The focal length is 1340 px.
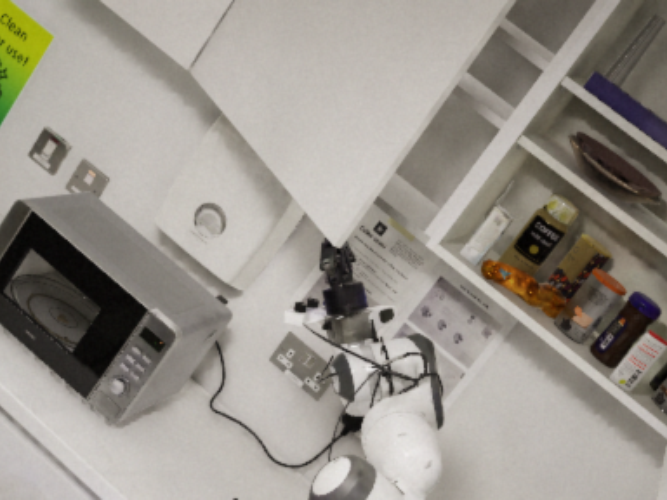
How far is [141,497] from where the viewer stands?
2531 mm

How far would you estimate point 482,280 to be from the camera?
2.55m

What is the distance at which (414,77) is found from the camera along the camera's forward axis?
226.1 cm

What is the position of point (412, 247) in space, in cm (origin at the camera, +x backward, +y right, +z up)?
(-286.5, 16.9, 0.6)

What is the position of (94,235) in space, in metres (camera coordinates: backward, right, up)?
(-2.750, -0.492, 0.030)

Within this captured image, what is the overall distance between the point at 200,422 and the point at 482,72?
3.177 feet

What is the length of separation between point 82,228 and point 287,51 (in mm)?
591

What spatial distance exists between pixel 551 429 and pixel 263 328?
67.3cm

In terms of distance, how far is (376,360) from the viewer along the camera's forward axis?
7.397 feet

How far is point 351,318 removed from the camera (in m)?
2.33

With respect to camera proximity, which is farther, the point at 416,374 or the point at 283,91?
the point at 283,91

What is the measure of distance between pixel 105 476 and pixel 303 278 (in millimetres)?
679

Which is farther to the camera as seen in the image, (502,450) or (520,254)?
(502,450)

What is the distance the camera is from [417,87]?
225.0 centimetres

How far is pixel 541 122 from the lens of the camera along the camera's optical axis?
2602mm

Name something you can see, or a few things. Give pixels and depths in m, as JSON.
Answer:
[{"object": "microwave", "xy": [158, 316], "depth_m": 2.606}]

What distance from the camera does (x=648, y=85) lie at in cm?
266.7

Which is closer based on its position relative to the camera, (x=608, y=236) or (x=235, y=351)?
(x=608, y=236)
